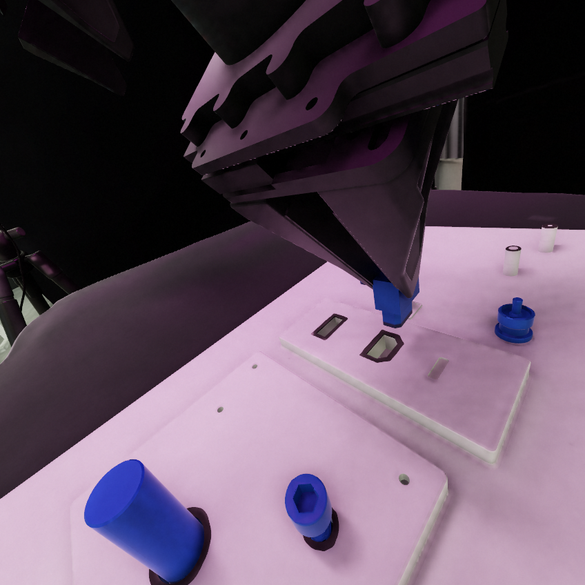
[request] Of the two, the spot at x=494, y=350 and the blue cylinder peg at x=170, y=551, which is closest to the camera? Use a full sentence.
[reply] When the spot at x=494, y=350 and the blue cylinder peg at x=170, y=551 are compared by distance to the camera, the closer is the blue cylinder peg at x=170, y=551.
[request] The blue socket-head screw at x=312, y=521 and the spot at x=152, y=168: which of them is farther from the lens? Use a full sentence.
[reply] Out of the blue socket-head screw at x=312, y=521 and the spot at x=152, y=168, the one further from the camera is the spot at x=152, y=168.
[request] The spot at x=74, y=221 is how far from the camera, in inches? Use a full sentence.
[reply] The range from the camera to the spot at x=74, y=221 is 37.5 inches.
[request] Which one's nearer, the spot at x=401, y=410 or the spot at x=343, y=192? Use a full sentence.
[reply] Looking at the spot at x=401, y=410 and the spot at x=343, y=192, the camera sits closer to the spot at x=343, y=192.
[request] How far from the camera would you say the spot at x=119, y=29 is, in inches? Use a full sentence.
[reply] Along the camera's viewing axis, the spot at x=119, y=29 is 6.9 inches out.
